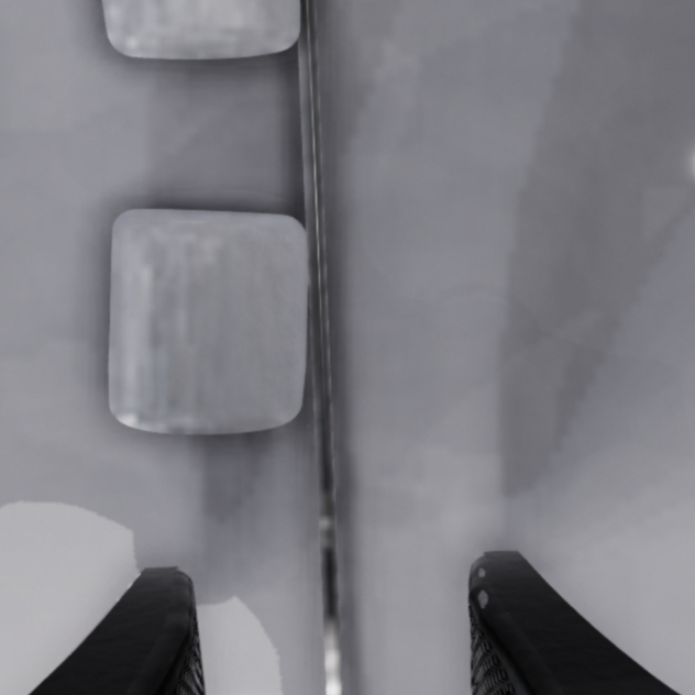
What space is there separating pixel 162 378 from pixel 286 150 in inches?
1.35

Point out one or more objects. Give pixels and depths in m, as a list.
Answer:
- thin rod (327,521): 0.131 m

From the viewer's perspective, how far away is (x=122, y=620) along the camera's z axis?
106 millimetres

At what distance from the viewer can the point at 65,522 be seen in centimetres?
14.0

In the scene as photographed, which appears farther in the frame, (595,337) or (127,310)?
(595,337)

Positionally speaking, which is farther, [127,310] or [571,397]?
[571,397]

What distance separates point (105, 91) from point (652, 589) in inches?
3.85

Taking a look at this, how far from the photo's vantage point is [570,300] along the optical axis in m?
0.135

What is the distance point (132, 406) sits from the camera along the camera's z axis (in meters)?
0.116

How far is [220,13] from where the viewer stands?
107 mm

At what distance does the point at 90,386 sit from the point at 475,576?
55mm

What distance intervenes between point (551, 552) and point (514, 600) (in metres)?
0.038

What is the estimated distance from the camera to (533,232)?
13.3cm

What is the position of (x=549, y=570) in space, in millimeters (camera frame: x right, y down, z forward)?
(28, 31, 144)

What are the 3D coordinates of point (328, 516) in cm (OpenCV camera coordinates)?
(-0.2, 2.1, 13.1)

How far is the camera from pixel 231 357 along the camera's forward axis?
4.55 inches

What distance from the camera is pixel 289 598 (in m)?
0.143

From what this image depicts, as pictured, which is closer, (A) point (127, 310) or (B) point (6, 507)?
(A) point (127, 310)
